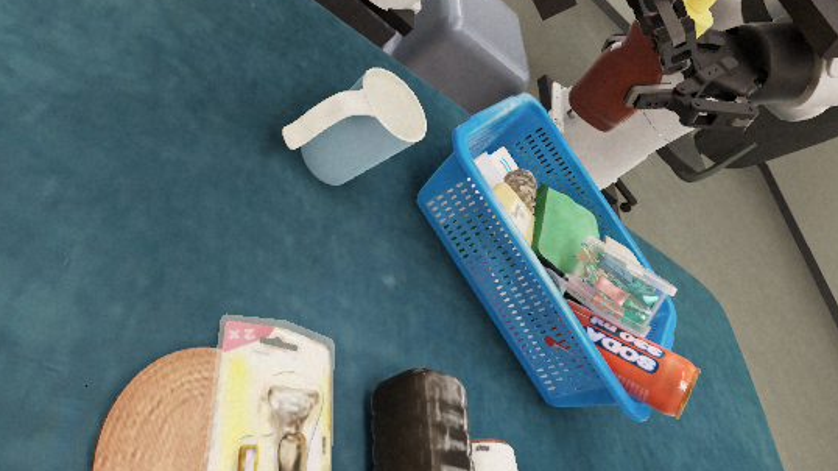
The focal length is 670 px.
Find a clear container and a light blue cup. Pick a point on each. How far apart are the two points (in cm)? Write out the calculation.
Clear container: at (634, 315), depth ≈ 66.4 cm
Light blue cup: at (332, 150), depth ≈ 62.7 cm
Difference in the image plane ≈ 33.7 cm
Depth difference = 66.4 − 62.7 = 3.7 cm
Total distance = √(difference in the image plane² + depth difference²) = √(33.7² + 3.7²) = 33.9 cm
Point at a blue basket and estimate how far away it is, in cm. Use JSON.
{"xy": [527, 117], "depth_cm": 88.4}
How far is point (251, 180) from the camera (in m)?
0.592
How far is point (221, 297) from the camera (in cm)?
50.8
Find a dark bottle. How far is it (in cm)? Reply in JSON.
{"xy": [421, 456], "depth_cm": 48.9}
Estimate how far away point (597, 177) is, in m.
1.118
